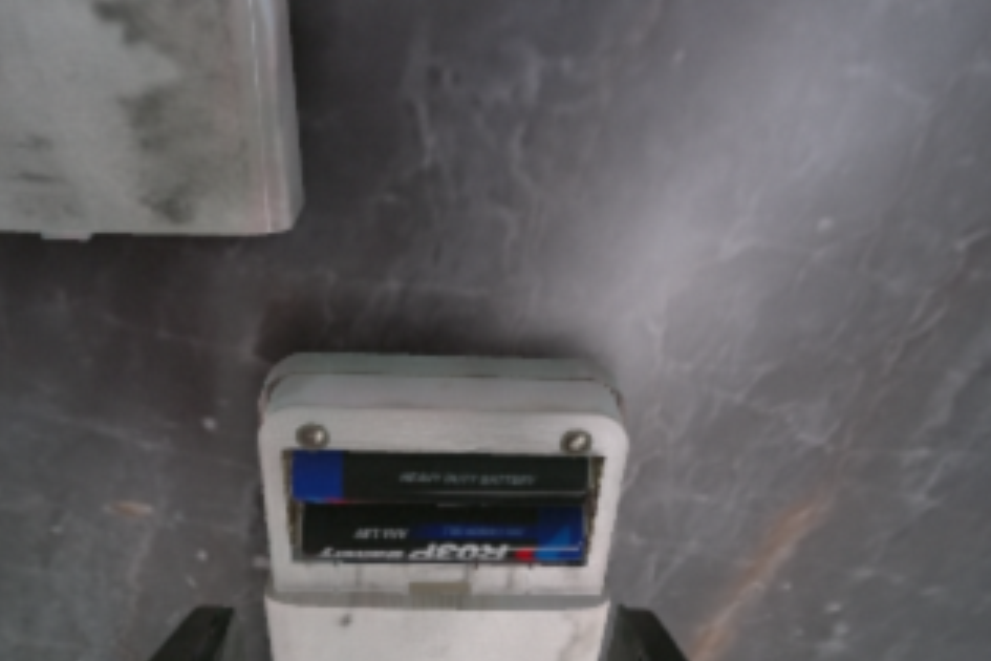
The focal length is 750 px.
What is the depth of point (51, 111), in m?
0.082
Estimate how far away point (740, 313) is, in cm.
11.0
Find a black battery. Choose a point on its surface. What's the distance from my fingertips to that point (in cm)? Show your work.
Where the fingertips would meet: at (429, 653), depth ≈ 9.8 cm
Black battery: at (470, 486), depth ≈ 10.5 cm
Ahead = object depth - fingertip depth = 10.5 - 9.8 = 0.7 cm
Right of the fingertips ≈ 0.5 cm
Down from the fingertips ≈ -2.0 cm
Distance = √(ahead² + right² + down²) = √(0.7² + 0.5² + (-2.0)²) = 2.2 cm
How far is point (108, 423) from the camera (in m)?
0.118
